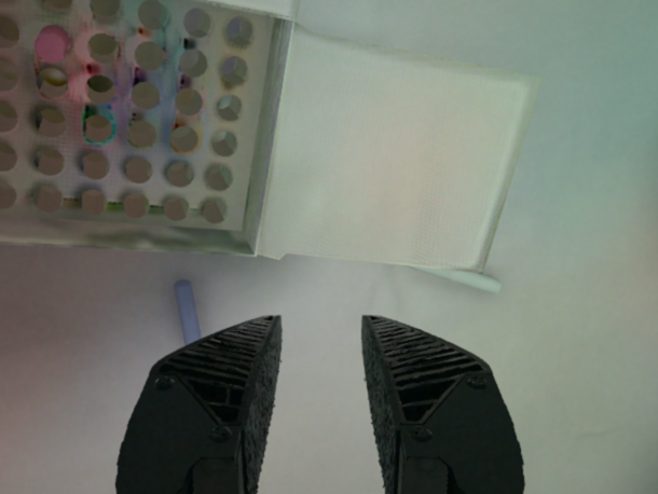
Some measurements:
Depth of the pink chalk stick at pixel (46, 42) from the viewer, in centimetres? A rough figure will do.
approximately 17 cm
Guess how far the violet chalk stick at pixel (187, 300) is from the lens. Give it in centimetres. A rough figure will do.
approximately 28 cm
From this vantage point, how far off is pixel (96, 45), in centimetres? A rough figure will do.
approximately 23 cm
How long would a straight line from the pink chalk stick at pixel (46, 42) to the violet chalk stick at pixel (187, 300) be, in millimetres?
approximately 141 mm
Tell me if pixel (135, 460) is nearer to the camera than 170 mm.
yes
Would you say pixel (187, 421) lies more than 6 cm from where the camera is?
yes
